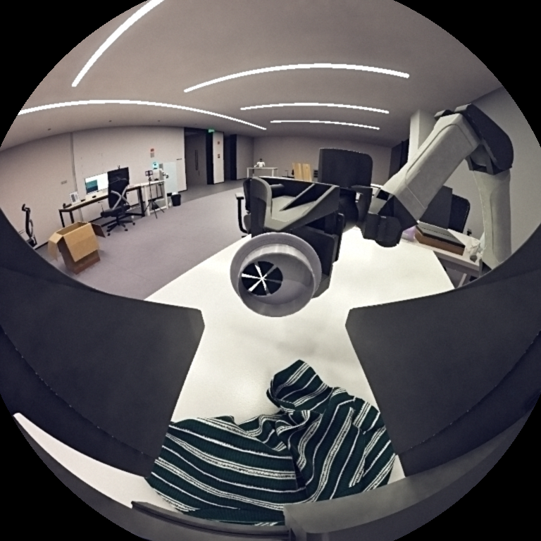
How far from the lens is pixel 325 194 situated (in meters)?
0.143

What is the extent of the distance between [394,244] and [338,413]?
0.225 m

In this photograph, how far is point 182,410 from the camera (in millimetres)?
194

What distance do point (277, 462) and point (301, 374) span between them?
0.116 meters

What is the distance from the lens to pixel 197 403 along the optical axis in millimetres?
206

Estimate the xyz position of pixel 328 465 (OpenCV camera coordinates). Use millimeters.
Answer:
(59, 198, 134)

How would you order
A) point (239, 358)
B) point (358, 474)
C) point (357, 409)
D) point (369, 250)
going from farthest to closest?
point (369, 250) > point (239, 358) > point (357, 409) > point (358, 474)

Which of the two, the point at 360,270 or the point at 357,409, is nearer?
the point at 357,409

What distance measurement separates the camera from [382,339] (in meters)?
0.063

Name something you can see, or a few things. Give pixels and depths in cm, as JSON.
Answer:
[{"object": "shallow brown box", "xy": [438, 242], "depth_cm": 68.7}]

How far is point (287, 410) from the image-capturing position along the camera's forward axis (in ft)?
0.598

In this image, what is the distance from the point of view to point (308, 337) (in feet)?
1.022

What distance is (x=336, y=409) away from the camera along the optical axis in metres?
0.173

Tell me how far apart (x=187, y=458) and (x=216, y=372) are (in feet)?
0.436

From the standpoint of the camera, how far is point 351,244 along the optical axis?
2.178 ft

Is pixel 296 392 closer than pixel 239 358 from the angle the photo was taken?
Yes

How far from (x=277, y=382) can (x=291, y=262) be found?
0.528ft

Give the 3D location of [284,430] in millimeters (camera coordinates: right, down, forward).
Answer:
(13, 153, 153)
